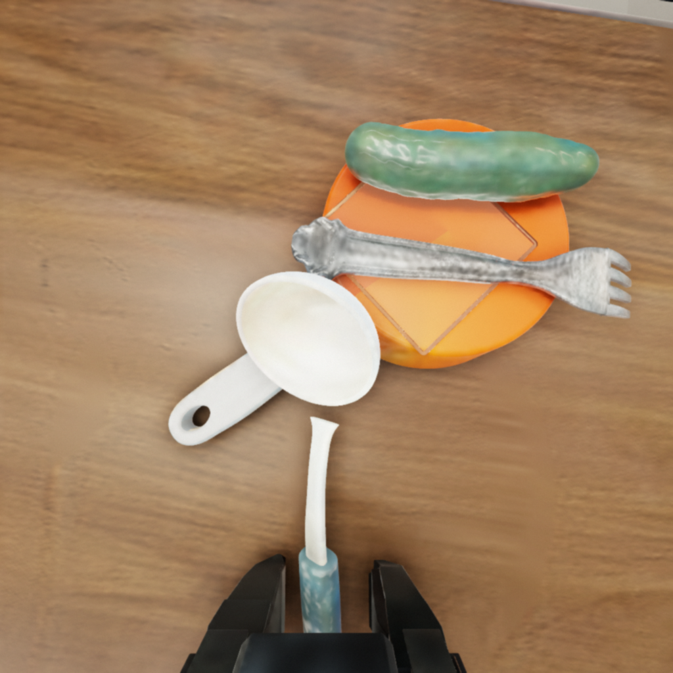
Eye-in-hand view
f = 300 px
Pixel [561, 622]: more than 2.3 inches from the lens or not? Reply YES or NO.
YES.
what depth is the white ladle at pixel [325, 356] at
The camera is 4.3 inches from the white ladle at pixel [325, 356].
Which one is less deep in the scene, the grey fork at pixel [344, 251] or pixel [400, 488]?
The grey fork at pixel [344, 251] is closer.
